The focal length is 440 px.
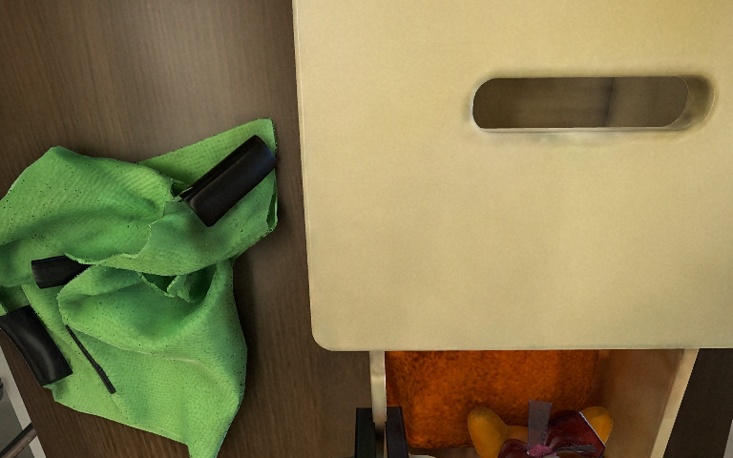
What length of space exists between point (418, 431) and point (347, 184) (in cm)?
14.5

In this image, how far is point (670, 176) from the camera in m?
0.115

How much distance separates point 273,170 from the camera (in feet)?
0.730

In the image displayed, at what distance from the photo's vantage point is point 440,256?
0.123 meters

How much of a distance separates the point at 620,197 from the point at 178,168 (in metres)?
0.198

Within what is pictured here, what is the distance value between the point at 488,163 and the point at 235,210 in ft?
0.453

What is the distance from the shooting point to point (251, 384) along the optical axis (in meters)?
0.270

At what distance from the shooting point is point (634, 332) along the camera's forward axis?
13.2 centimetres

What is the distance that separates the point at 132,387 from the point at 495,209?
0.244m

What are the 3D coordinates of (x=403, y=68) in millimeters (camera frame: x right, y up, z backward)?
(9, 39, -105)

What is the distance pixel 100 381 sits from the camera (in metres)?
0.262

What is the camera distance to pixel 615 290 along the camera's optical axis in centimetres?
12.7

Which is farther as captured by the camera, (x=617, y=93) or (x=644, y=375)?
(x=617, y=93)

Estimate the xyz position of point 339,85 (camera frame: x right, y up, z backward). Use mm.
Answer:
(-7, 35, -107)

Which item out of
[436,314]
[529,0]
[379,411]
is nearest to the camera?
[529,0]

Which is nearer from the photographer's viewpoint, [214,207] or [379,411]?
[379,411]

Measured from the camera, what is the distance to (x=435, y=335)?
5.23 inches
